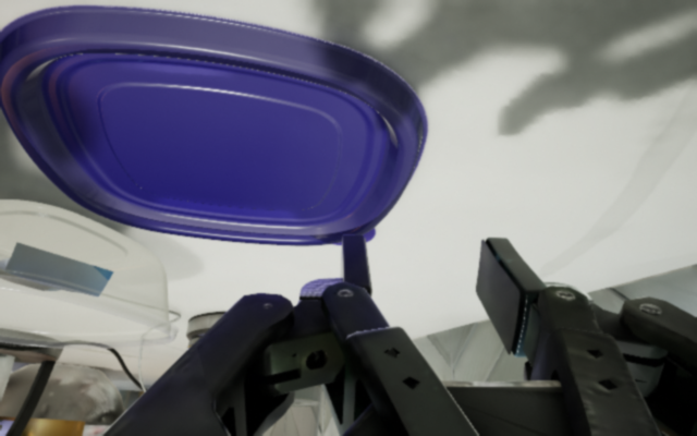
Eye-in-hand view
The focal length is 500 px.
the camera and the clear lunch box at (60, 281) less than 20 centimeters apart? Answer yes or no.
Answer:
No.
